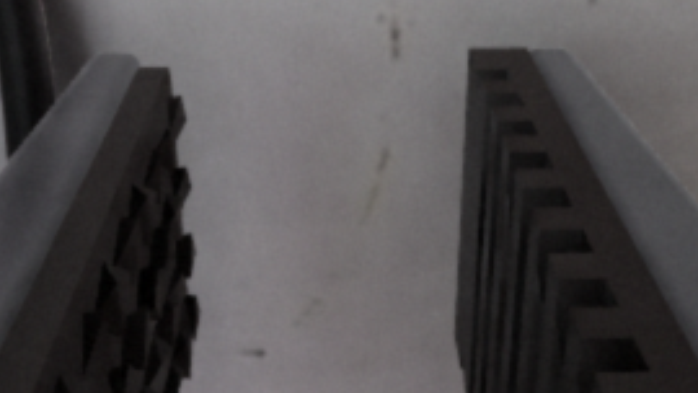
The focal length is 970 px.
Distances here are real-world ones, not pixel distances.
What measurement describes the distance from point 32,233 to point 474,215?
0.101 feet

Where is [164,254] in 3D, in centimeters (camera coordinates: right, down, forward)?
(-1.1, 0.3, 5.9)

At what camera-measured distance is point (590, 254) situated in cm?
4.3

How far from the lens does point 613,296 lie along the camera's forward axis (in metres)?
0.040

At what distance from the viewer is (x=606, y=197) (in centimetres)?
4.7

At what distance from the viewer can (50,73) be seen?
0.289ft

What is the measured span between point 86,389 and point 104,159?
16 millimetres

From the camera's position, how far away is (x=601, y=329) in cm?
3.8

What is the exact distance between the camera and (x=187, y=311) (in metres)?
0.072

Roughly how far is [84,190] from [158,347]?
1.4 cm

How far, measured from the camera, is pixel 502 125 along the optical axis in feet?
0.182

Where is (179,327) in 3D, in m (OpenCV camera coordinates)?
(-0.012, 0.009, 0.071)

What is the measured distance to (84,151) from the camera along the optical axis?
5.3cm

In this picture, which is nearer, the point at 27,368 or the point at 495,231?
the point at 27,368

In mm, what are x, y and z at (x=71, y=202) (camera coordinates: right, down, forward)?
(-14, 0, 49)

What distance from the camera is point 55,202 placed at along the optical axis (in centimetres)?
4.8
